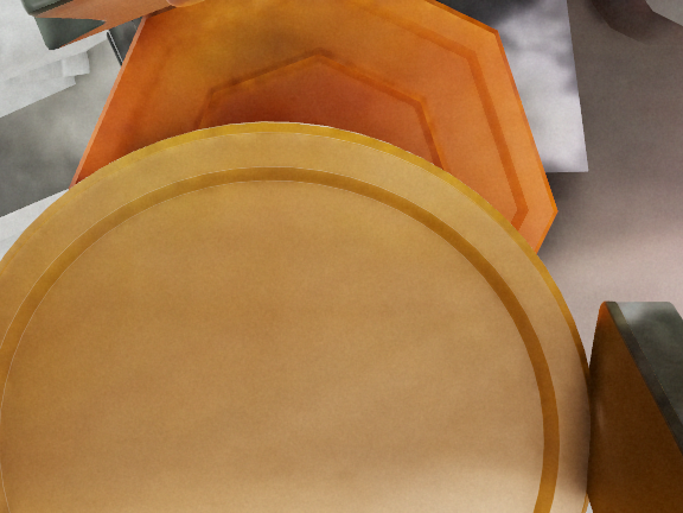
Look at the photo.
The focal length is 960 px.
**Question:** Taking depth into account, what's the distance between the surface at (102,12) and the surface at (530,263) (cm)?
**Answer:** 5.2cm.

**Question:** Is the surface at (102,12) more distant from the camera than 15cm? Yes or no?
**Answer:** No.

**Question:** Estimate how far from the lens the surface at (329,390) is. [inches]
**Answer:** 3.9in.

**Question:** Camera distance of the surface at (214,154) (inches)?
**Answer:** 3.7in.

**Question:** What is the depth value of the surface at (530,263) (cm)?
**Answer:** 9.8cm.

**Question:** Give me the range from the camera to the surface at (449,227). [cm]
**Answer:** 9.7cm.

